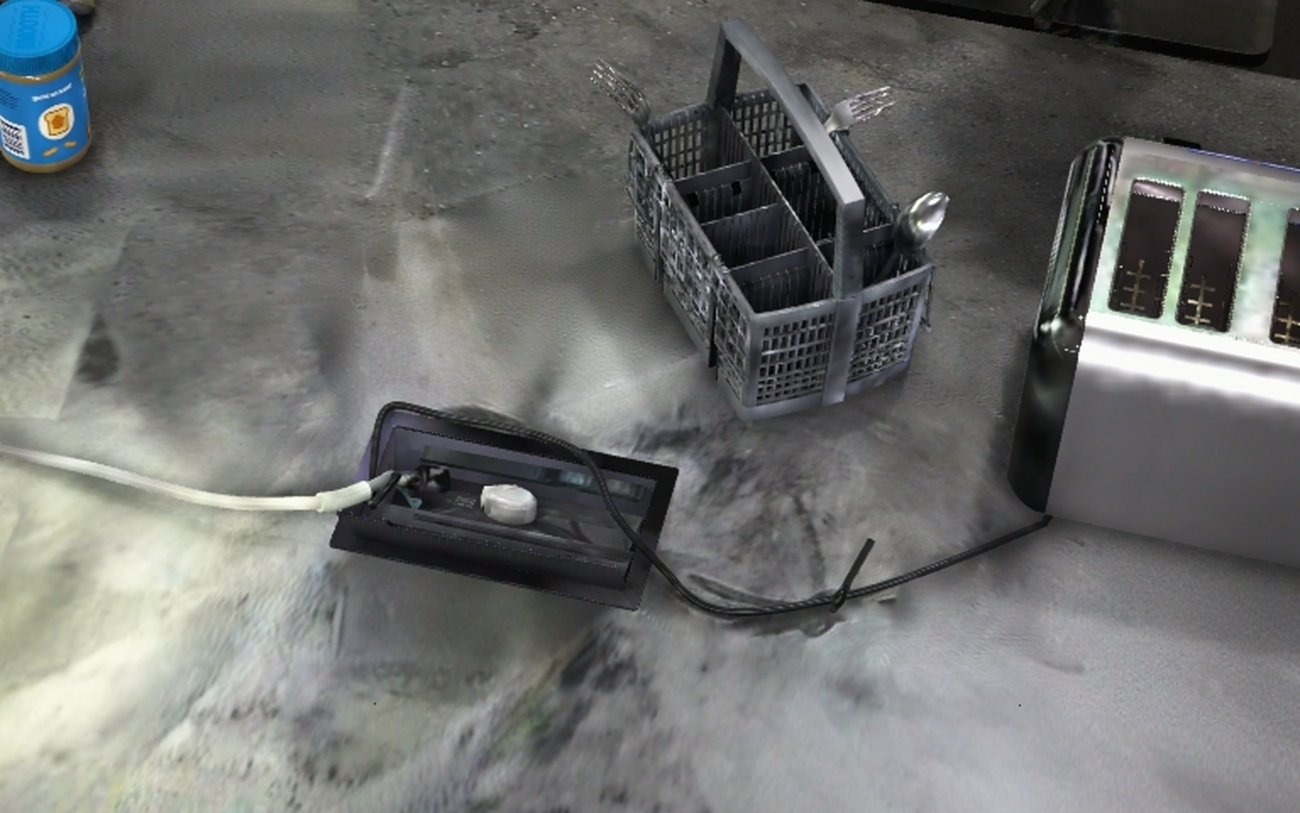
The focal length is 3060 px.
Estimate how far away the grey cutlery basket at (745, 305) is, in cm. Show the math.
Real size: about 25.8 cm
Opposite edges: (693, 105), (867, 389)
Apparent size = sqrt((867 - 693)^2 + (389 - 105)^2) = 333 px
Depth = focal length * real size / apparent size = 3060 * 25.8 / 333 = 237.1 cm
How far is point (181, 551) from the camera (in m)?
2.18
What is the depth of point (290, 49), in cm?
254.4
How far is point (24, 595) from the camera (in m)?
2.15
